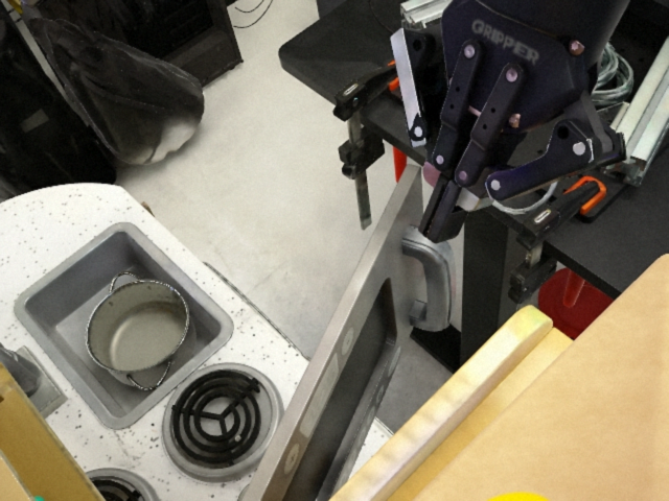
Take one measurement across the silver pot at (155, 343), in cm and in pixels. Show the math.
Physical size ≈ 12.9 cm
Edge pixels: (114, 376), (172, 285)
Size in pixels = √((172 − 114)² + (376 − 285)²) = 108 px
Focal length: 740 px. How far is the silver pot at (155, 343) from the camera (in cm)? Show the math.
Distance from the camera = focal length × physical size ÷ size in pixels = 740 × 12.9 ÷ 108 = 88.4 cm
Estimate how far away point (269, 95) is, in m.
1.901
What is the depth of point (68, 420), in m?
0.841
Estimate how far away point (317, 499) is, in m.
0.478
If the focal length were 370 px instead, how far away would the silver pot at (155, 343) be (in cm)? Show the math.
Distance from the camera = focal length × physical size ÷ size in pixels = 370 × 12.9 ÷ 108 = 44.2 cm
